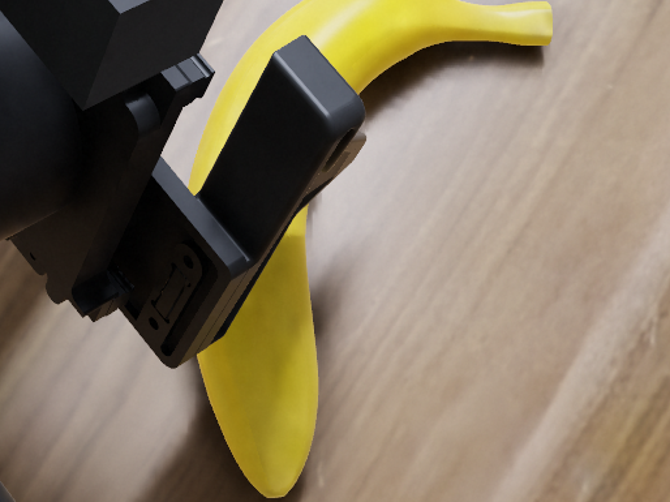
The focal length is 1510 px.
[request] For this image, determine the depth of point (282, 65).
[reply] 11.4 inches
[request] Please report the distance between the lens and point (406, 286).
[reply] 17.5 inches
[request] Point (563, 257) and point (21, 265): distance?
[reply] 6.3 inches
